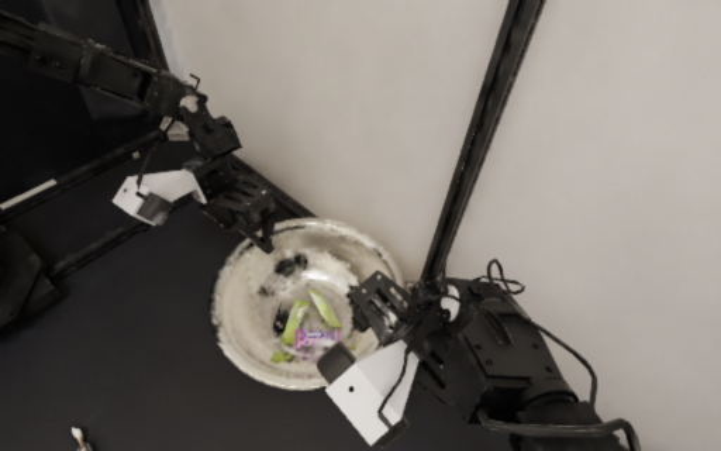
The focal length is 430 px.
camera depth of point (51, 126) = 0.71 m.
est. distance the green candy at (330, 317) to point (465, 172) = 0.29 m.
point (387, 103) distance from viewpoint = 0.49 m.
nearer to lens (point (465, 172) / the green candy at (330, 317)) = Point (465, 172).
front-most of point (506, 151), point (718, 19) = Point (718, 19).
